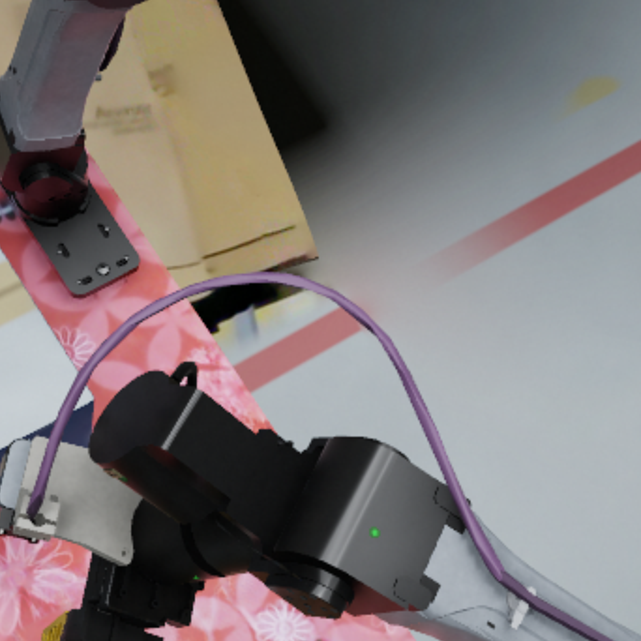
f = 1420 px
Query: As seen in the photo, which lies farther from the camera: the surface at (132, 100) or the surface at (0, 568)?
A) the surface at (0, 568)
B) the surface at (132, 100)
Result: B
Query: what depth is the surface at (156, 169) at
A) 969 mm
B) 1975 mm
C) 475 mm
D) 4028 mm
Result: B
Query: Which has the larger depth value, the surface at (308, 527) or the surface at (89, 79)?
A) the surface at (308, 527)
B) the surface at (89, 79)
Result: B
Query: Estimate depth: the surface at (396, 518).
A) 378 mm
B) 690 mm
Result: B
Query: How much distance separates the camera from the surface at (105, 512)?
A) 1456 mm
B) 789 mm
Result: B
